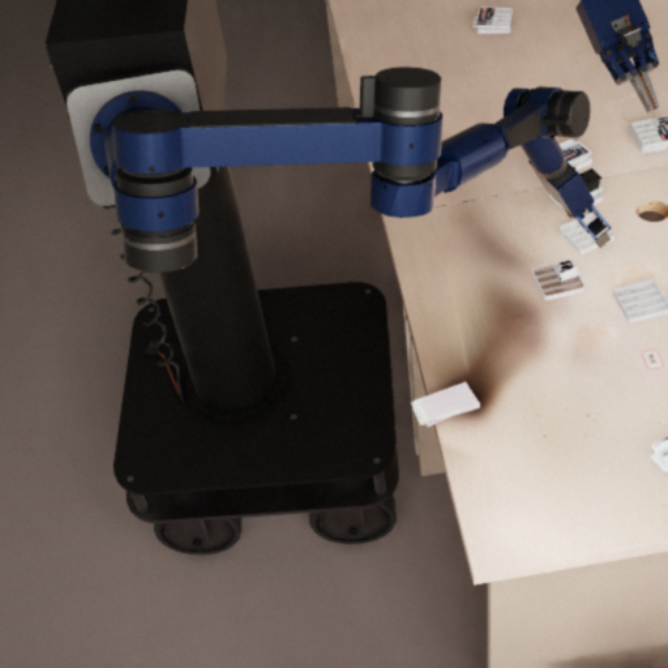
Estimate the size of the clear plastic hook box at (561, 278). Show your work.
Actual size ~ 7.3 cm
Edge pixels: (537, 285), (581, 274)
Apparent size = sqrt((581 - 537)**2 + (285 - 274)**2) = 45 px
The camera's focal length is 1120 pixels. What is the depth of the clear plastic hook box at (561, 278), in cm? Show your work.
Depth = focal length * actual size / apparent size = 1120 * 7.3 / 45 = 181.7 cm
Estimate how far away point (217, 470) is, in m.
2.040
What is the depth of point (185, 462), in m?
2.059
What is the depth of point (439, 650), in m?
2.174
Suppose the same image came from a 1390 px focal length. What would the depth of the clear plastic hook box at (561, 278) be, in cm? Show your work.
Depth = focal length * actual size / apparent size = 1390 * 7.3 / 45 = 225.5 cm
